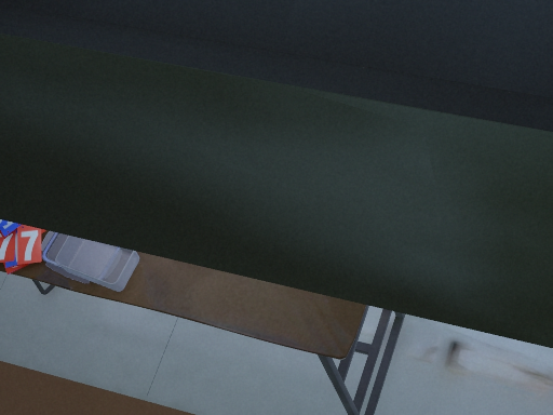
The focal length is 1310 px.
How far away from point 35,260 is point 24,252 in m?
0.050

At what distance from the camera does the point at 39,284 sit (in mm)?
5292

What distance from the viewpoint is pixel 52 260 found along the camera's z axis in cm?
419.4

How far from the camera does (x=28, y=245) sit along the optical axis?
13.867ft

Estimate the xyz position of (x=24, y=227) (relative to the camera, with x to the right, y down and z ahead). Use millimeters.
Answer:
(-822, 65, 4257)

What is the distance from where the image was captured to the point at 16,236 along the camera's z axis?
425.9cm

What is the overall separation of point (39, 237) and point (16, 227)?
0.086 metres

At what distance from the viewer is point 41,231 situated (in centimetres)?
425.7

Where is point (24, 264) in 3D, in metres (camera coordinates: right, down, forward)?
(-0.813, 0.183, 4.211)

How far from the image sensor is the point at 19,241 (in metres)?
4.236

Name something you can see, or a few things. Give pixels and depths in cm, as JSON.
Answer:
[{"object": "red card", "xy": [32, 253], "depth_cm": 421.3}]

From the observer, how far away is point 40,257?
4204 mm

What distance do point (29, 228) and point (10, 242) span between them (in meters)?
0.078

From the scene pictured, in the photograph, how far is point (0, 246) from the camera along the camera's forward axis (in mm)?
4250
